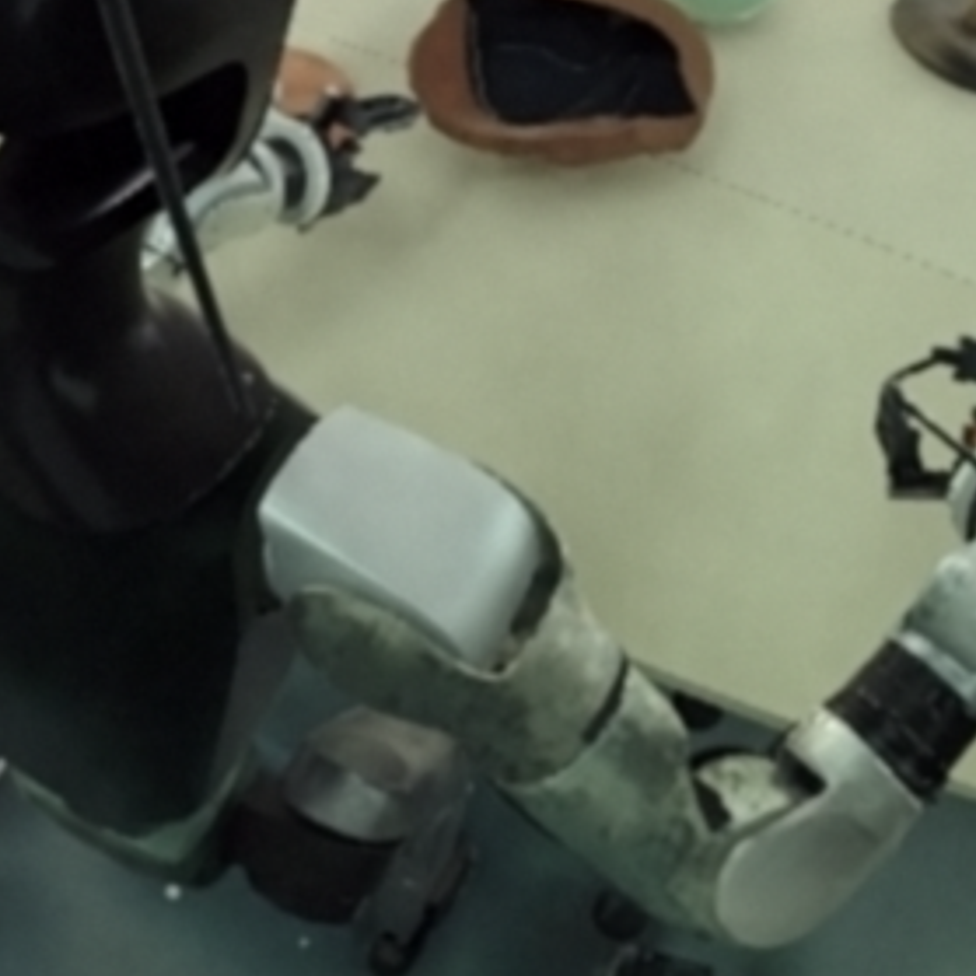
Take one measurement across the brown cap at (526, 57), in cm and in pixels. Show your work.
True size ~ 23.1 cm
Opposite edges: (412, 37), (713, 90)
Size in pixels = sqrt((713 - 412)**2 + (90 - 37)**2) = 306 px
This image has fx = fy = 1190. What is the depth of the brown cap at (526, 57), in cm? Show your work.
Depth = focal length * true size / size in pixels = 1190 * 23.1 / 306 = 89.8 cm
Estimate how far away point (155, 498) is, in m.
0.343
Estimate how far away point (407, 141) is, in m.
0.902
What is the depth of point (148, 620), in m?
0.370
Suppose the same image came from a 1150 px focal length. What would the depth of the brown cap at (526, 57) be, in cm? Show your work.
Depth = focal length * true size / size in pixels = 1150 * 23.1 / 306 = 86.8 cm
